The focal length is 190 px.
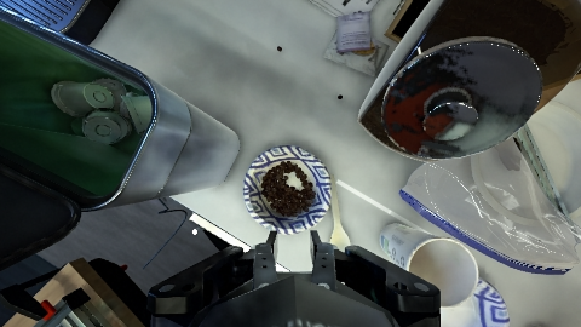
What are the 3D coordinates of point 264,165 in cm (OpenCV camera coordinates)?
(-4.5, 0.4, 33.8)

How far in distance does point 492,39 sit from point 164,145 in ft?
0.976

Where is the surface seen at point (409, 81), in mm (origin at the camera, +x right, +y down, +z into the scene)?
(126, -86, 197)

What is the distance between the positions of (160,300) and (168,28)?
1.567 feet

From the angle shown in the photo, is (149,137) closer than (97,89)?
Yes

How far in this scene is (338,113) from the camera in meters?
0.360

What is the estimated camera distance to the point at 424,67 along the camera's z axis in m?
0.185

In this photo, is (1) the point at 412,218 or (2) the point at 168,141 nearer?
(2) the point at 168,141

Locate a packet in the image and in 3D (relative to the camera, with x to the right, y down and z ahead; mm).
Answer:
(372, 58), at (156, -198, 358)

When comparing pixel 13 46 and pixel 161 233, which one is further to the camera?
pixel 161 233

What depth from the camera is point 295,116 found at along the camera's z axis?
364 millimetres

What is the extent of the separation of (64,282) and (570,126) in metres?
1.111

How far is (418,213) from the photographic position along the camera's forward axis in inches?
13.60

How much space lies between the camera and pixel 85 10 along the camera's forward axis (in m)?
0.353

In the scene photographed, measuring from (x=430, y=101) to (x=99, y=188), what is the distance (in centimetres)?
33.9

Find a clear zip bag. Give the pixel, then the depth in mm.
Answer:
(453,193), 295 mm

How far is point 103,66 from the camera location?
16.2 centimetres

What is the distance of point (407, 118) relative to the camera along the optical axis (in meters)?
0.219

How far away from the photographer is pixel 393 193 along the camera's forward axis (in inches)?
13.74
